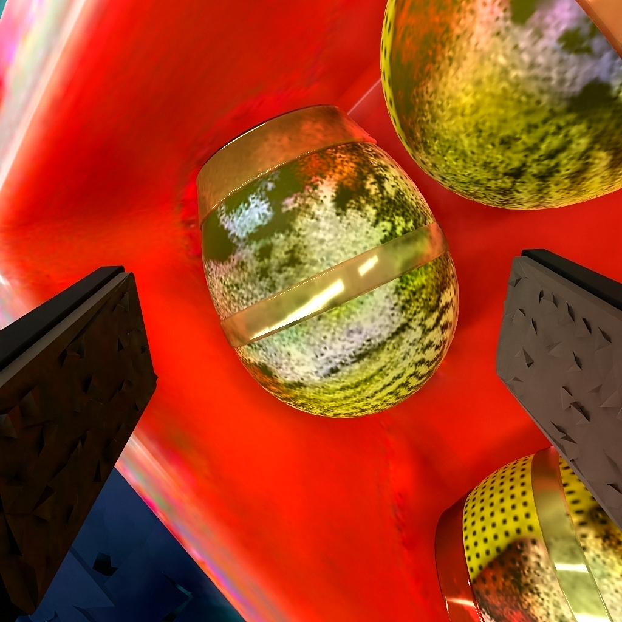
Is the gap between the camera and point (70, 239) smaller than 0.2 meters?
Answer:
Yep.
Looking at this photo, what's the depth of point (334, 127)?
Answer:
About 8.3 centimeters.
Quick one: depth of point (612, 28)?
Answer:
About 4.7 centimeters.
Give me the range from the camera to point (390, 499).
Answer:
About 12.2 centimeters.
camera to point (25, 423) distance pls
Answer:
About 4.6 centimeters.
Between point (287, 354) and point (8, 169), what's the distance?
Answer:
About 5.6 centimeters.
